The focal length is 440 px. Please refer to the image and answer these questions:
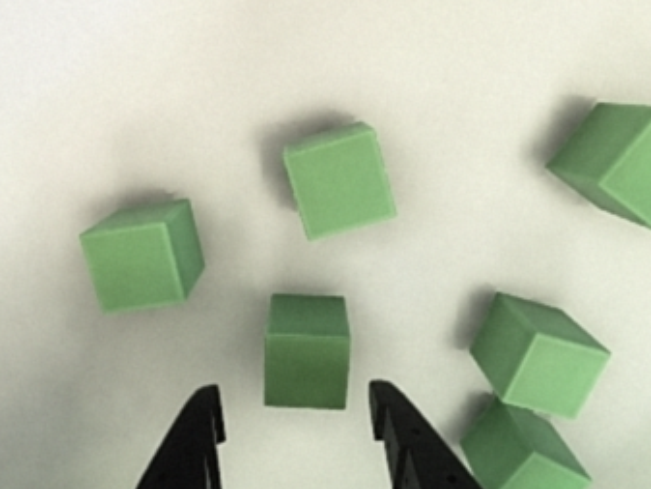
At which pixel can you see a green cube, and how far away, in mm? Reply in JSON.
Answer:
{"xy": [298, 354], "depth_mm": 106}

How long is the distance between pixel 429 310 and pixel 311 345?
0.127 ft

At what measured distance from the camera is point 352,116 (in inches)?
4.16

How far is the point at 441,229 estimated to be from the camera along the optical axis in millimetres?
118

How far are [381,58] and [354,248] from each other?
49 mm

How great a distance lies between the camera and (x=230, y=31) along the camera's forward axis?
0.317ft

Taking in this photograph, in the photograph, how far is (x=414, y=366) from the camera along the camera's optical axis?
0.440 feet

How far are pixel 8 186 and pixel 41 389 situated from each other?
0.059m

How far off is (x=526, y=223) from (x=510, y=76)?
3.8cm

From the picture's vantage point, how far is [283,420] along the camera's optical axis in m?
0.140

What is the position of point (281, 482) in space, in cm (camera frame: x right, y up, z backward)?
(-1.6, -7.1, -15.0)

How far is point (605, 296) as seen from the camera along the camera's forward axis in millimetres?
131

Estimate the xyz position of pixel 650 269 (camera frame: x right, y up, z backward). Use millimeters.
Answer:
(87, -4, -128)

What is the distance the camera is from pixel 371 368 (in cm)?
13.3

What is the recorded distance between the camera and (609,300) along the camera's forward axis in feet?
0.430
